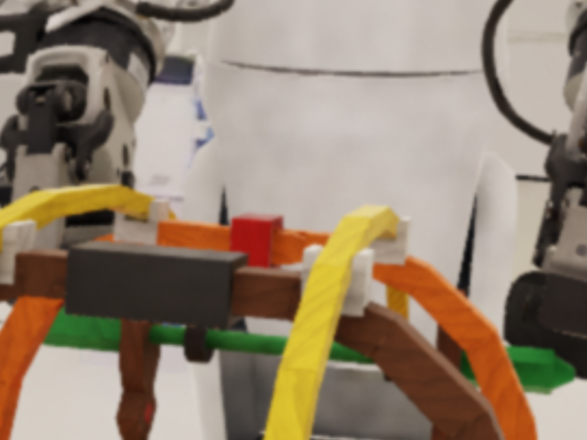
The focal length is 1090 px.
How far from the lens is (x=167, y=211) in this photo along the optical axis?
39.2 cm

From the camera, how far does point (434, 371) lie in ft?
0.864

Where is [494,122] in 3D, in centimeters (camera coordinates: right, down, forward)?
(14.0, -6.8, 74.4)

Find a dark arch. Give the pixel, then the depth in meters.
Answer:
(462, 421), 0.263 meters

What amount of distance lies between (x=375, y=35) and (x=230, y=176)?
0.134 metres

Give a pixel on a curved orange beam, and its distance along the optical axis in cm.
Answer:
(24, 326), 39.8 cm

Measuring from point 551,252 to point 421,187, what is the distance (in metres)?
0.228

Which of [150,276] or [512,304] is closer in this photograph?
[150,276]

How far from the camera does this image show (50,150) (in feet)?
1.594

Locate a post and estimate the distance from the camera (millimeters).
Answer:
(144, 356), 458 millimeters

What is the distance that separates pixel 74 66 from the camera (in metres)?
0.521

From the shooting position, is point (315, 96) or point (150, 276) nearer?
point (150, 276)

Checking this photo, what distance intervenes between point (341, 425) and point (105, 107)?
622 millimetres

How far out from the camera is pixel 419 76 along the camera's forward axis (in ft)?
2.329

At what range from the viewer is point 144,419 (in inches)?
18.35

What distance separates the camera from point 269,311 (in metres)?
0.271

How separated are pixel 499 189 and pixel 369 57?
0.487ft

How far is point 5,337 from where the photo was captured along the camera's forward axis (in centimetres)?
40.0

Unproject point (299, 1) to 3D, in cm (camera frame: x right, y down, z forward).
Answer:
(0.4, -14.2, 70.3)
